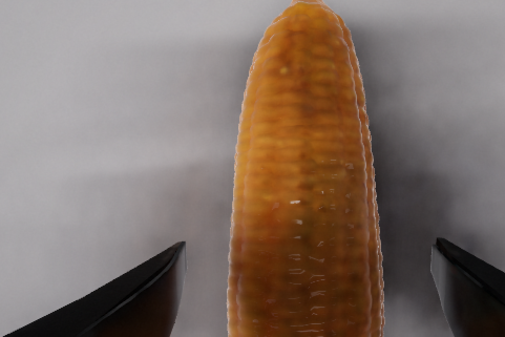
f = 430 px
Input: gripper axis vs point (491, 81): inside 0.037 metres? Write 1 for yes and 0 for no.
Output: 0
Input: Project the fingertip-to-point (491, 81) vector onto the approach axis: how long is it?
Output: 0.048 metres
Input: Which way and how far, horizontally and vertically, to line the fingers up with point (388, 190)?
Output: right by 0.030 metres / up by 0.008 metres
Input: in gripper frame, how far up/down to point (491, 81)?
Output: up by 0.047 metres
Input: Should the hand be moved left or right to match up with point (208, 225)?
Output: left
